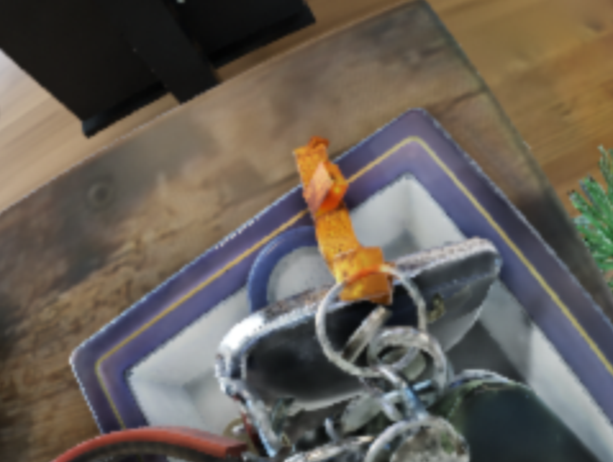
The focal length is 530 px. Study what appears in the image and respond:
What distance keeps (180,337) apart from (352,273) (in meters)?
0.065

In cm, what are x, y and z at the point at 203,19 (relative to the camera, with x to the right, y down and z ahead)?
(-17.3, -35.2, 82.4)

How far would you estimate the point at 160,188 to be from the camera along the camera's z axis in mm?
202

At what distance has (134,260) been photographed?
0.194m

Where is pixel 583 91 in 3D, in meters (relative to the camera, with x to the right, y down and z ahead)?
(0.559, -0.285, 0.946)

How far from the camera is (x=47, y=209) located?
0.704ft

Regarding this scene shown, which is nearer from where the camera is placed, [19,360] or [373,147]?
[373,147]

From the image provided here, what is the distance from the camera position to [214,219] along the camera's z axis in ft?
0.626

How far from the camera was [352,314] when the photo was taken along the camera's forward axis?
12.4cm

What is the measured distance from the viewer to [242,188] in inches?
7.56

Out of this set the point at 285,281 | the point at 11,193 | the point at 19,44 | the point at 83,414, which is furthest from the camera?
the point at 11,193

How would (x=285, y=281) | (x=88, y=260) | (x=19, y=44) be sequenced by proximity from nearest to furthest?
1. (x=285, y=281)
2. (x=88, y=260)
3. (x=19, y=44)

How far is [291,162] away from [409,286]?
90 millimetres

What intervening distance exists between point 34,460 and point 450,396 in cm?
16.3

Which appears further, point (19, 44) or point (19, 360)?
point (19, 44)

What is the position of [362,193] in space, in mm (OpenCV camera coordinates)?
(16, -11, 152)

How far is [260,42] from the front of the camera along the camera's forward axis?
89.4 cm

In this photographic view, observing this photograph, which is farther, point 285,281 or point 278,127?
point 278,127

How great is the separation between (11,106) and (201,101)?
4.750 ft

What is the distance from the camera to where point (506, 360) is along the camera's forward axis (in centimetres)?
14.5

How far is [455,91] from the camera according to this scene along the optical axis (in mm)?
183

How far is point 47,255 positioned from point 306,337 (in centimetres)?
13.8

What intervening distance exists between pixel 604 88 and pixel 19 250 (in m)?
1.073
